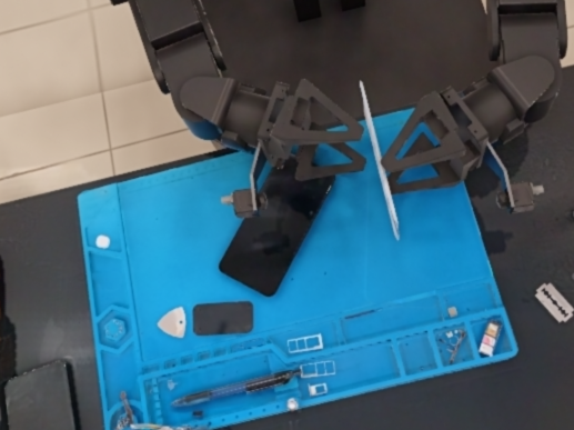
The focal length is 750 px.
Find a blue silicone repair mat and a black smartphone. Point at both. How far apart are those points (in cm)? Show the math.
Blue silicone repair mat: pixel (352, 246), depth ≈ 85.6 cm
Black smartphone: pixel (47, 386), depth ≈ 83.5 cm
Offset across the image ≈ 37.5 cm
Depth offset = 85.6 − 83.5 = 2.1 cm
Straight-line distance = √(offset across the image² + depth offset²) = √(37.5² + 2.1²) = 37.6 cm
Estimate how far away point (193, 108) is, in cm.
78.7
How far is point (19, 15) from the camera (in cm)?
194.9
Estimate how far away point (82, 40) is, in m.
1.90
